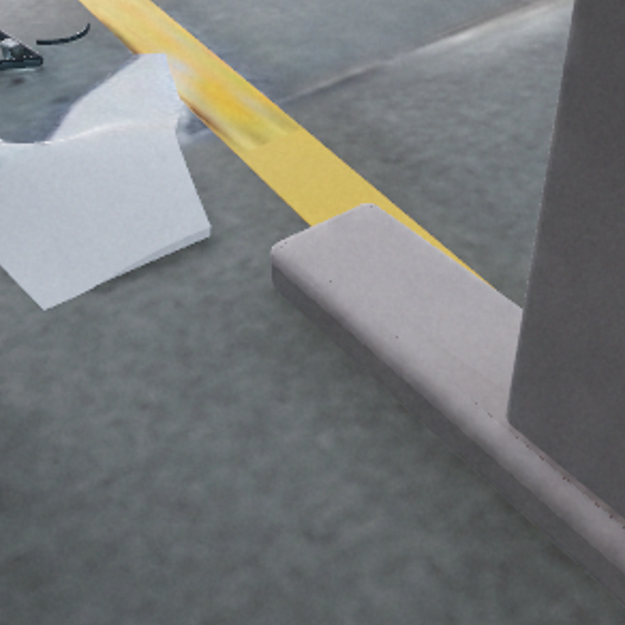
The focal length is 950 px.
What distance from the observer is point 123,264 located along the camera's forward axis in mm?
513

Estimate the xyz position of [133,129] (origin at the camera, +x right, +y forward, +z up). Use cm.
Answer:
(-11.2, 59.0, 11.4)

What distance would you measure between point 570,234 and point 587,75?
2.06 inches

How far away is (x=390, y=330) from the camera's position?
0.429 metres

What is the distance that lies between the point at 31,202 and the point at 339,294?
0.202 meters

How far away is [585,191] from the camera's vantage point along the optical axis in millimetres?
298

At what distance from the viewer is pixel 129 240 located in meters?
0.521

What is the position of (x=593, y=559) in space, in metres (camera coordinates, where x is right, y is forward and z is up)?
(0.102, 0.353, -0.091)

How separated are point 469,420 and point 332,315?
0.297ft

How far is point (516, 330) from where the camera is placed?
16.80 inches

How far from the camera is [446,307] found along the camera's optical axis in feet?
1.444

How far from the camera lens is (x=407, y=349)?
1.376 feet

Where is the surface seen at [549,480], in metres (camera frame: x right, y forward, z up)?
(0.088, 0.364, -0.064)

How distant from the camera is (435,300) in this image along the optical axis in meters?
0.444

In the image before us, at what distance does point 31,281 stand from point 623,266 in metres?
0.328

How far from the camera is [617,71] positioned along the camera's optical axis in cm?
27.0
